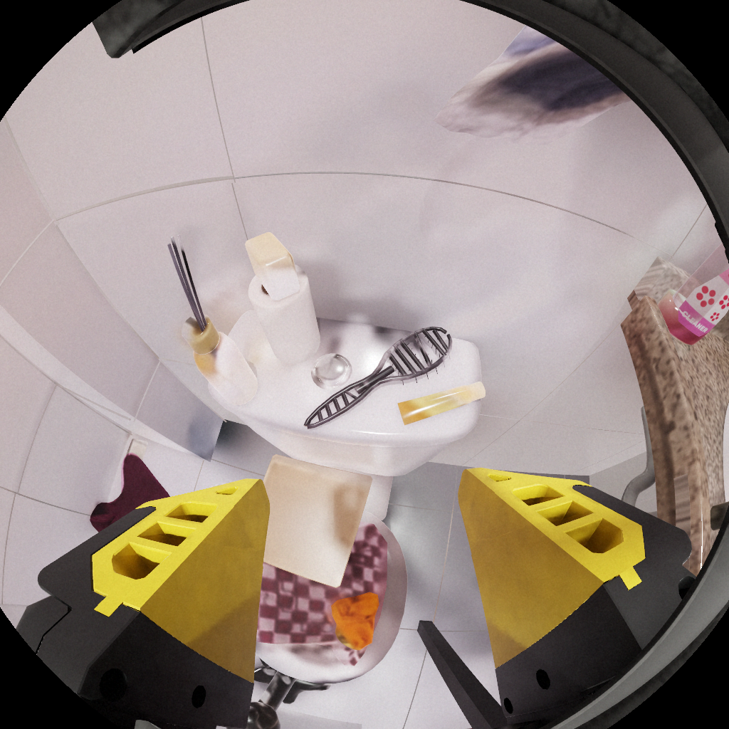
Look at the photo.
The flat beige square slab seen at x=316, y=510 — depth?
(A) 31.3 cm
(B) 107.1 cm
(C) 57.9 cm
C
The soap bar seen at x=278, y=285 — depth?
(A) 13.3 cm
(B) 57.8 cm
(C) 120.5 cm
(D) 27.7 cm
D
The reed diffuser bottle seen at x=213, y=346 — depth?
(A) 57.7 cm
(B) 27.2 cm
B
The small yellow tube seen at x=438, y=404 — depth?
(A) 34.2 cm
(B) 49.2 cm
A
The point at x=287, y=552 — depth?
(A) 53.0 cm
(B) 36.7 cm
A
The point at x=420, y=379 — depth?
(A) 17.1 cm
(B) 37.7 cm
B
